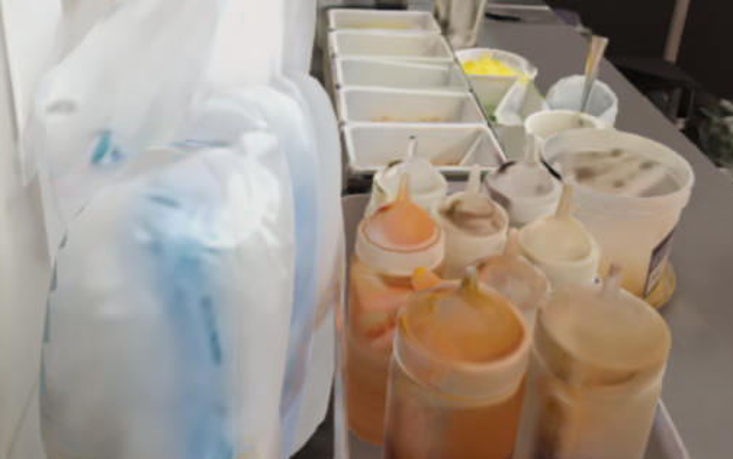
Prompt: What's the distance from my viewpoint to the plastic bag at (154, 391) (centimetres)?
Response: 28.8

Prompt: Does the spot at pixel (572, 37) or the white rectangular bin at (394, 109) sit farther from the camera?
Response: spot at pixel (572, 37)

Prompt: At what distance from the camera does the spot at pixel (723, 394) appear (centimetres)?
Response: 58.8

